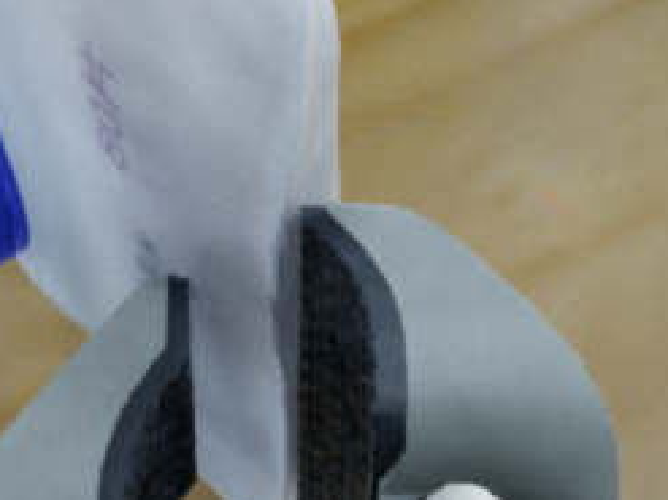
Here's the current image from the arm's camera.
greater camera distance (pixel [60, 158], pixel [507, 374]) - pixel [60, 158]
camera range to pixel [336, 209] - 0.101 m
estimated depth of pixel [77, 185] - 0.143 m
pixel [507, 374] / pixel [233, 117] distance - 0.037 m
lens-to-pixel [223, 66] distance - 0.102 m
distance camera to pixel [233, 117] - 0.104 m
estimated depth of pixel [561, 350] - 0.089 m
